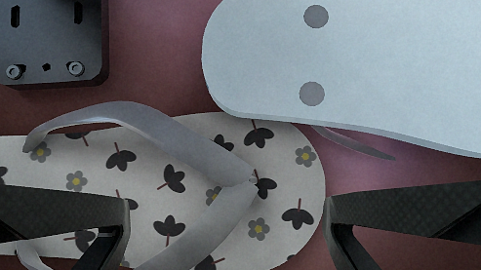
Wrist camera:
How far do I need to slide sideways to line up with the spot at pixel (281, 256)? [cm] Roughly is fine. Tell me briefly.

3 cm to the right or so.

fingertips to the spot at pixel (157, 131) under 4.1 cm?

No.

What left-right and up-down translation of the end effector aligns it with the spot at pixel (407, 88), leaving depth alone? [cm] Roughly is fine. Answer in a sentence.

Jog 10 cm to the right and 6 cm up.

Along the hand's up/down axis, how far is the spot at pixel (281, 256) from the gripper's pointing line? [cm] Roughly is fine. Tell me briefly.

4 cm down in the wrist view.

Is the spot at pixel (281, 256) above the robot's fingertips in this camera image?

No.

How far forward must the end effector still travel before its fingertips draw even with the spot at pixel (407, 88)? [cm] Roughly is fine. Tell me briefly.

Roughly 5 cm.

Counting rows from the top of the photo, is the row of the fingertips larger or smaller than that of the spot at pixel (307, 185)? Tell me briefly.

The row number is larger for the fingertips.

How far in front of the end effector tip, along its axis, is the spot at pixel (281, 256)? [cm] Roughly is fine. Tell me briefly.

Something like 5 cm.

